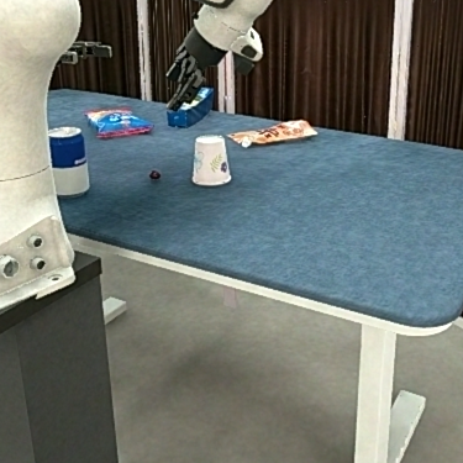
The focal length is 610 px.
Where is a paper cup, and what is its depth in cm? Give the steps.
Location: (208, 167)
Edges: (211, 136), (211, 185)
Size in pixels = 185 - 136 = 49 px
Physical size ≈ 9.6 cm
Distance from the camera = focal length × physical size / size in pixels = 610 × 9.6 / 49 = 119.5 cm
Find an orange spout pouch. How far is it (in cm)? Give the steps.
Location: (287, 133)
Edges: (228, 136), (312, 129)
Size in pixels = √((312 - 228)² + (136 - 129)²) = 84 px
Physical size ≈ 19.9 cm
Distance from the camera = focal length × physical size / size in pixels = 610 × 19.9 / 84 = 144.5 cm
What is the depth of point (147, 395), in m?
1.653
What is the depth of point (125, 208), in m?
1.046
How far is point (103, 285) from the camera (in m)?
2.190
